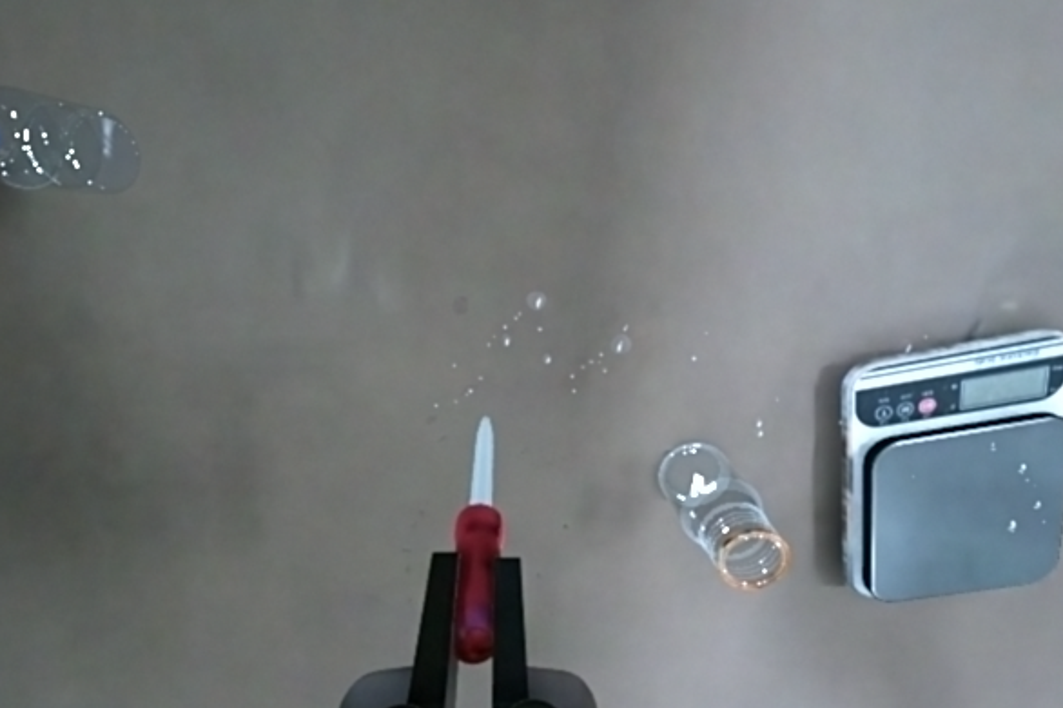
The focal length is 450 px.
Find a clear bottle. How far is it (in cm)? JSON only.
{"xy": [40, 124], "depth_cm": 25.0}
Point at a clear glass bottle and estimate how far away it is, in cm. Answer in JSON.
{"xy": [728, 534], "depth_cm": 27.4}
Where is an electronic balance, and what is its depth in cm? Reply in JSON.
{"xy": [989, 416], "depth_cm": 32.3}
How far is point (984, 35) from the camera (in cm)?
27.7
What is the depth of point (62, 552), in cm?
41.4
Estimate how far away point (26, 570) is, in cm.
42.2
